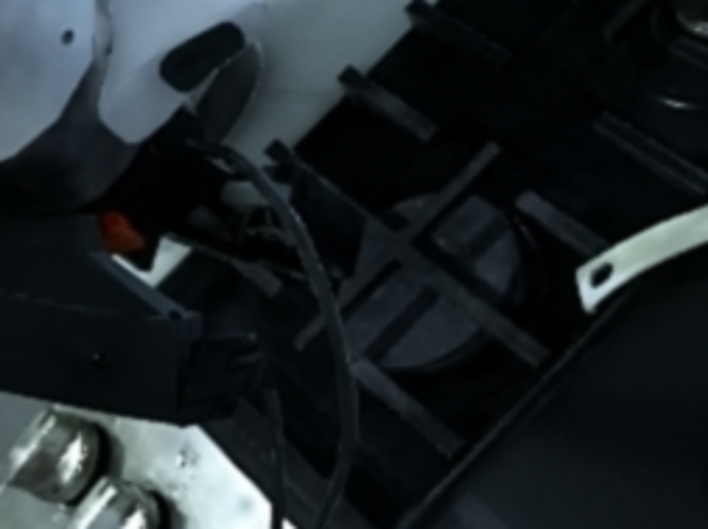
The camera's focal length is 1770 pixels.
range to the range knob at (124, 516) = 92 cm
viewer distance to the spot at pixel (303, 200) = 66 cm
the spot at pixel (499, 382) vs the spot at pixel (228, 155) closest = The spot at pixel (228, 155)
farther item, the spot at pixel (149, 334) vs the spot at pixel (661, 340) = The spot at pixel (661, 340)
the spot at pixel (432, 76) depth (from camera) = 104 cm
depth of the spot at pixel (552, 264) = 95 cm
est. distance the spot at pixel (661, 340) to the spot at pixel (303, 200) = 23 cm
